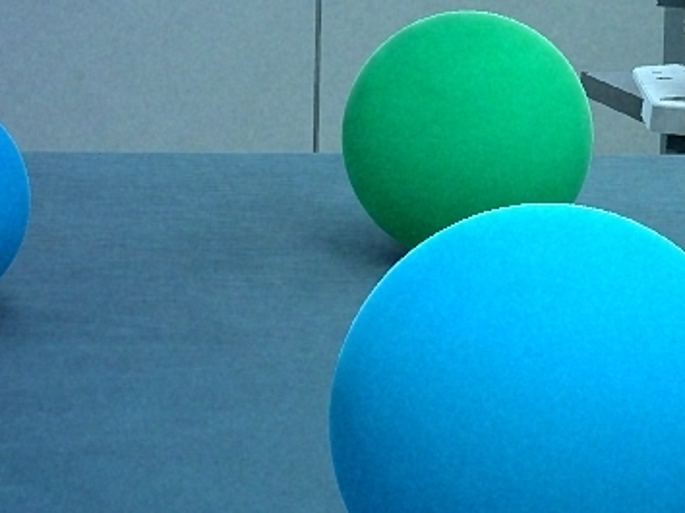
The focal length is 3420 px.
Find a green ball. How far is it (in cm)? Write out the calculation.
Pixel: (411, 134)
Opposite edges: (342, 154), (582, 87)
Apparent size = √((582 − 342)² + (154 − 87)²) = 249 px
True size ≈ 6.2 cm
Distance from the camera = focal length × true size / apparent size = 3420 × 6.2 / 249 = 85.2 cm
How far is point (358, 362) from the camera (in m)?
0.481
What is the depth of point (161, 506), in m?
0.571
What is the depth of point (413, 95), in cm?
83.2
